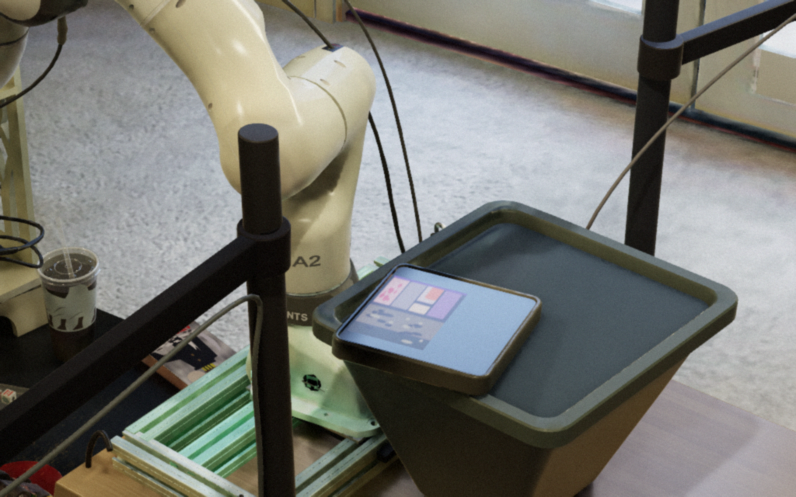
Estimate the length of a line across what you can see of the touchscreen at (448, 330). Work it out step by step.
Actual span ≈ 17.7 cm
Endpoints: (357, 306), (519, 350)
Span in pixels = √((519 − 357)² + (350 − 306)²) = 168 px
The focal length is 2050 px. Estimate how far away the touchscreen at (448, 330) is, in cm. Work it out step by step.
Distance = focal length × actual span ÷ span in pixels = 2050 × 17.7 ÷ 168 = 216.0 cm
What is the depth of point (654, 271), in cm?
227.1
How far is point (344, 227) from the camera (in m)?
2.326
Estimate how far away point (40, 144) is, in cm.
434.6
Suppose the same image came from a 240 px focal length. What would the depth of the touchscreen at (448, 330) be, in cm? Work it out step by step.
Distance = focal length × actual span ÷ span in pixels = 240 × 17.7 ÷ 168 = 25.3 cm
